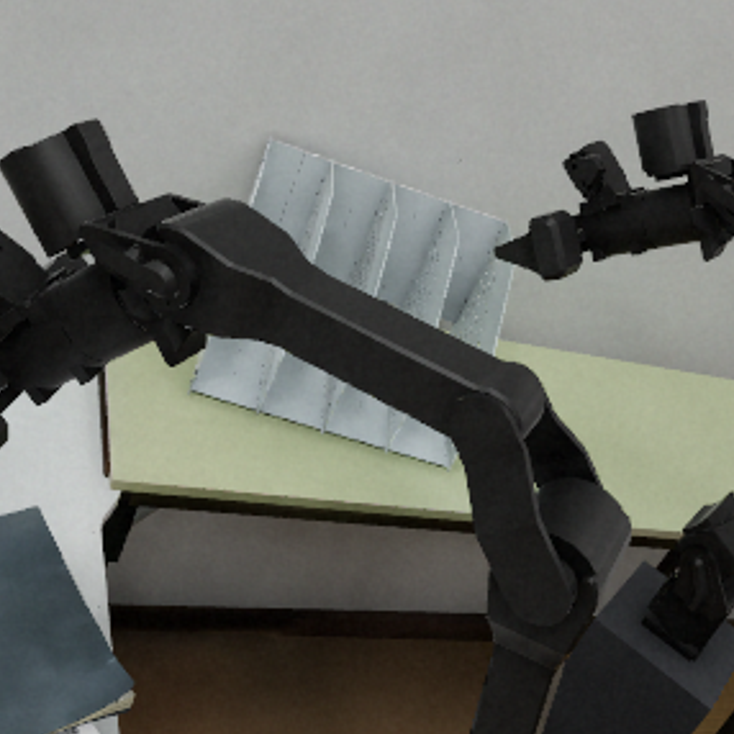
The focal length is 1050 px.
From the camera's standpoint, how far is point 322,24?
127.2 cm

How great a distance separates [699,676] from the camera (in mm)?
1071

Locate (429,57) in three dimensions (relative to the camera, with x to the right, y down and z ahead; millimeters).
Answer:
(82, -395, 1334)

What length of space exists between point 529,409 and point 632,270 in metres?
1.18

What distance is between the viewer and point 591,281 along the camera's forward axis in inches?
64.51

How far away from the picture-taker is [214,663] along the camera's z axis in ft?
6.14

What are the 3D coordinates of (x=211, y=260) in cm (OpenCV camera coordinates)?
(-8.0, -5.6, 55.1)

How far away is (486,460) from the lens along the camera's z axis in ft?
1.72

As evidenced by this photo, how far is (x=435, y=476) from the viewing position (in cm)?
130.7

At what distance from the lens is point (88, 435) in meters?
1.17

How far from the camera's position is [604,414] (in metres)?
1.57

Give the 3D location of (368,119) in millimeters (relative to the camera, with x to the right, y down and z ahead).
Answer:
(3, -324, 1368)

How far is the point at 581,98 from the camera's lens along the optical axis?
56.15 inches
